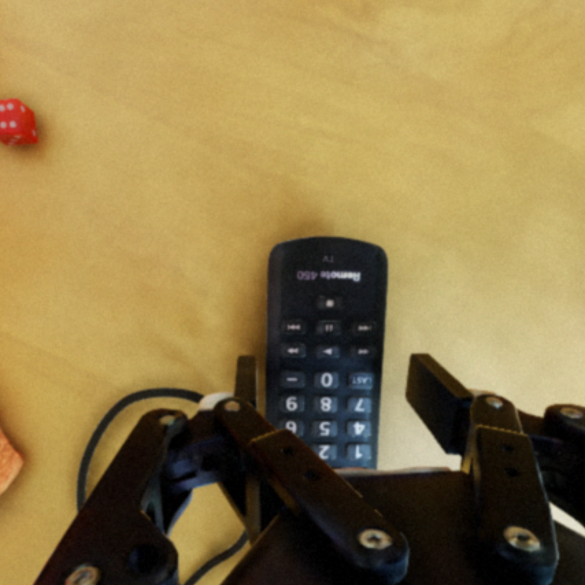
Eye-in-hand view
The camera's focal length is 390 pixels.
Which would the camera see as farther away: point (498, 421) or the red die at (2, 115)? The red die at (2, 115) lies farther out.
Pick the nearer of point (134, 445) and point (461, 436). Going with point (134, 445).
Given 30 mm, is point (341, 540) nearer the camera than that? Write 1 for yes and 0 for no. 0
